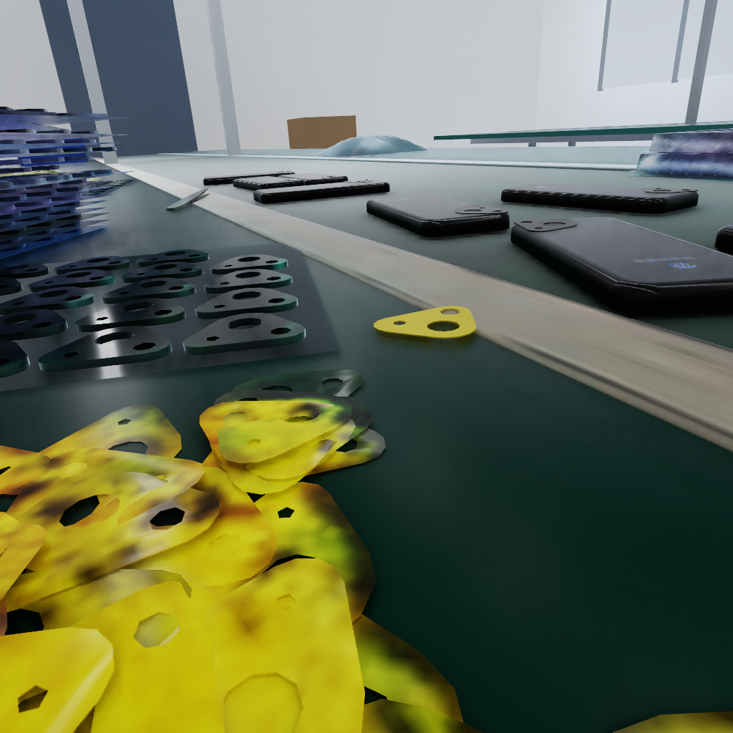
In this picture, how far from the camera is the black phone cover @ (272, 194)? Answer in a sentence. From the viewpoint of this photo, the black phone cover @ (272, 194) is 429 mm away.
What's the camera's distance to the yellow triangular plate @ (466, 324)? Answer in a sentence. The camera depth at the yellow triangular plate @ (466, 324) is 133 mm.
Guess how far pixel (249, 543) is from the lens. Tell me briefly. From the lens, pixel (249, 543) is about 66 mm away.
Which is nearer in depth, pixel (227, 295) or pixel (565, 530)? Answer in a sentence. Between pixel (227, 295) and pixel (565, 530), the one more in the foreground is pixel (565, 530).
From this vantage point, how far off is pixel (399, 144)? Answer in a sentence. Seen from the camera, pixel (399, 144) lies at a depth of 1301 mm.
Depth order question: does pixel (554, 524) come after pixel (655, 170) going away from the camera? Write 1 for yes and 0 for no. 0
Report the depth value at pixel (74, 300). Answer in a sentence. As far as I can tell, pixel (74, 300) is 170 mm from the camera.
Can you measure the yellow triangular plate @ (466, 324) to the black phone cover @ (272, 194)? Answer in a sentence. The distance of the yellow triangular plate @ (466, 324) from the black phone cover @ (272, 194) is about 338 mm.
